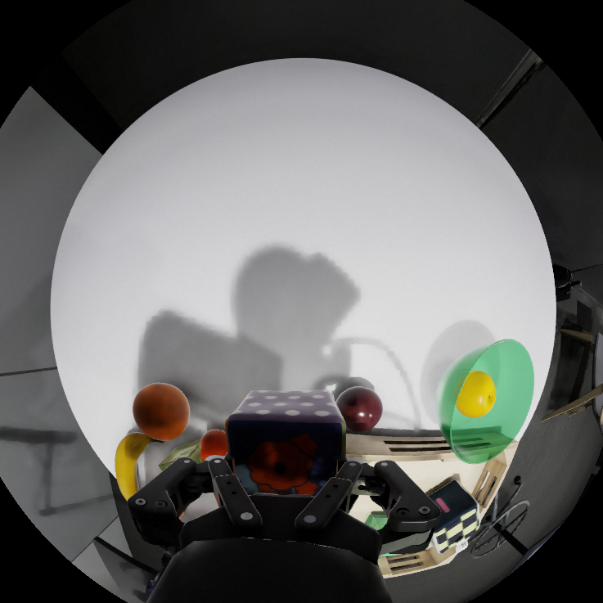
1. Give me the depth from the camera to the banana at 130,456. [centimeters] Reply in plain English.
The banana at 130,456 sits about 21.9cm away.
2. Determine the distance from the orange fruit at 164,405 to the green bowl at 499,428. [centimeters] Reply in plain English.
approx 41.8cm
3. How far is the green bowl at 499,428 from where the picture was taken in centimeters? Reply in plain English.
The green bowl at 499,428 sits about 21.0cm away.
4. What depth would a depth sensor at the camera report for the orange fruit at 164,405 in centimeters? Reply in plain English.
I'd say 20.5cm.
